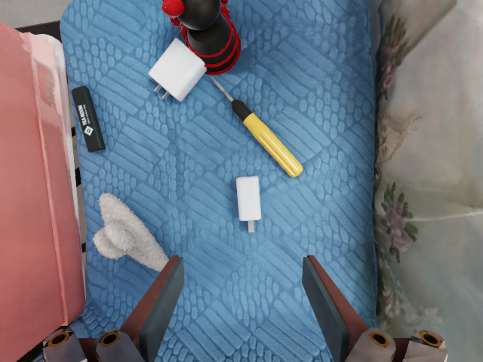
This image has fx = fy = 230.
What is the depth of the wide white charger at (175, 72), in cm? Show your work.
Actual size ≈ 5.0 cm
Opposite edges: (163, 87), (192, 52)
Size in pixels = √((192 − 163)² + (87 − 52)²) = 45 px
Distance from the camera = focal length × actual size ÷ size in pixels = 230 × 5.0 ÷ 45 = 25.6 cm
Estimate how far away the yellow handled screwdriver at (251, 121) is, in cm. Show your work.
Actual size ≈ 15.1 cm
Opposite edges: (211, 77), (299, 174)
Size in pixels = √((299 − 211)² + (174 − 77)²) = 131 px
Distance from the camera = focal length × actual size ÷ size in pixels = 230 × 15.1 ÷ 131 = 26.5 cm
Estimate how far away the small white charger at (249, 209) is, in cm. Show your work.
Actual size ≈ 6.4 cm
Opposite edges: (247, 176), (251, 232)
Size in pixels = √((251 − 247)² + (232 − 176)²) = 56 px
Distance from the camera = focal length × actual size ÷ size in pixels = 230 × 6.4 ÷ 56 = 26.3 cm
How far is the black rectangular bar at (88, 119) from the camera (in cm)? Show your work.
Actual size ≈ 8.1 cm
Opposite edges: (79, 86), (97, 151)
Size in pixels = √((97 − 79)² + (151 − 86)²) = 67 px
Distance from the camera = focal length × actual size ÷ size in pixels = 230 × 8.1 ÷ 67 = 27.8 cm
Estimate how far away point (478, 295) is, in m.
0.152
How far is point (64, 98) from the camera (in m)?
0.311
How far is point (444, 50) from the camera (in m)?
0.167
